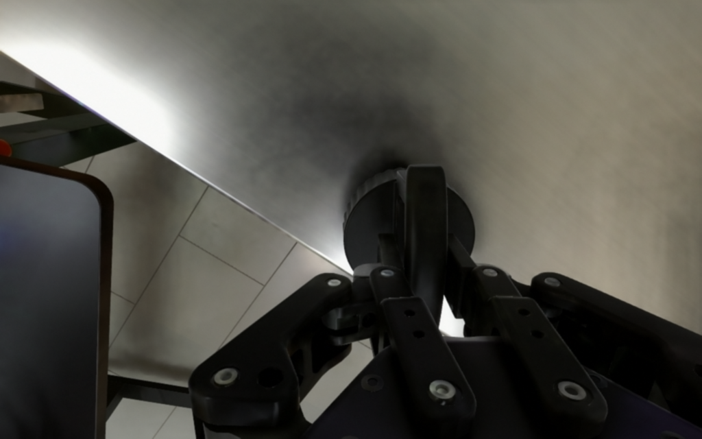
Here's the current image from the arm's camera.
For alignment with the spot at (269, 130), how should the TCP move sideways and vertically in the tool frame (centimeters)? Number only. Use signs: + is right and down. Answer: (-7.1, -5.1)
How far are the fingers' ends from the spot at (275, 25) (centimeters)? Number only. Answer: 12.6
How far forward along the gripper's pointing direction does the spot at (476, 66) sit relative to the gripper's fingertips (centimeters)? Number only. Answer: 4.0
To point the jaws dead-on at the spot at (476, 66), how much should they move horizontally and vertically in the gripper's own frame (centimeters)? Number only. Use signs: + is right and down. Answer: (3.3, -8.2)
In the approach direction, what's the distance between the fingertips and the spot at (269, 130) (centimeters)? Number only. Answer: 4.0
